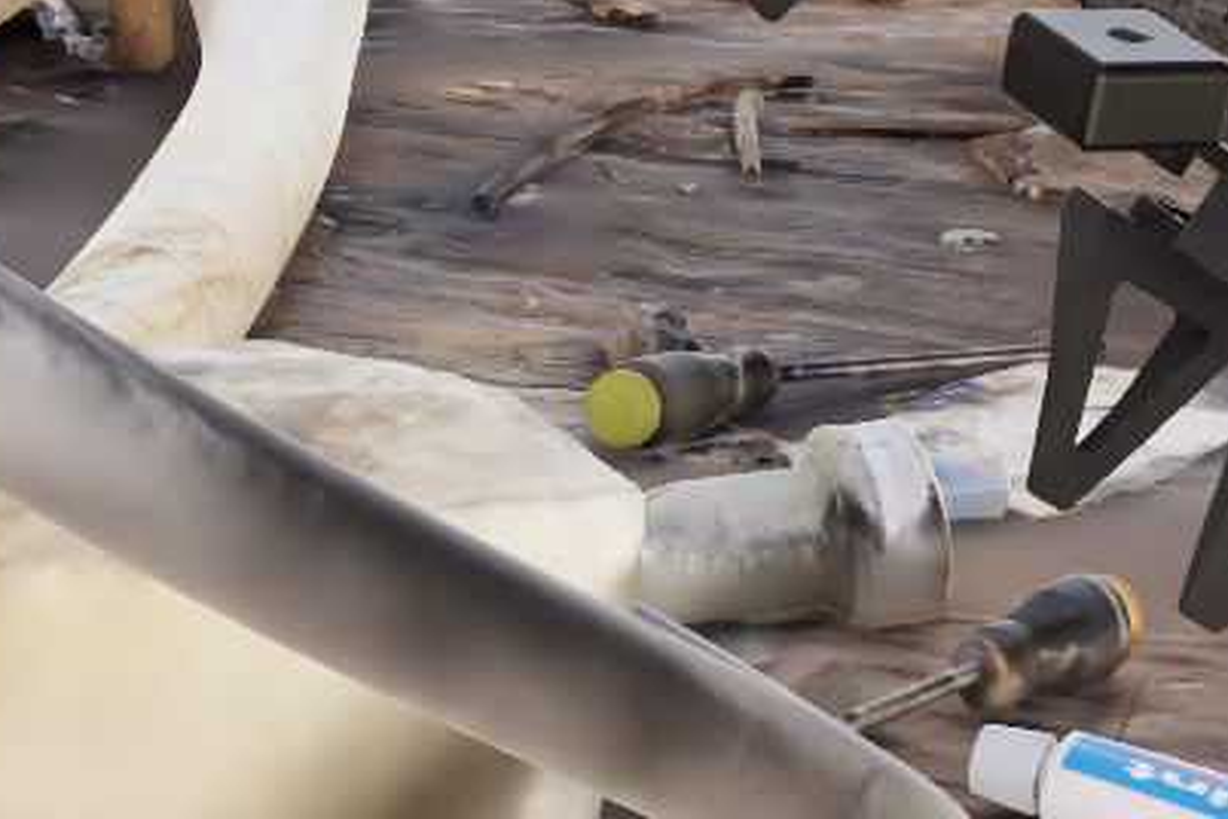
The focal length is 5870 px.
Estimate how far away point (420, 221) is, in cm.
211.4
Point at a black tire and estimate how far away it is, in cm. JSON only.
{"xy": [145, 447], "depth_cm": 102.8}
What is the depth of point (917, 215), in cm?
217.6
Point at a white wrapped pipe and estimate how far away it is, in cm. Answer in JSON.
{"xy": [190, 255], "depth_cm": 181.2}
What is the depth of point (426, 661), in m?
1.07
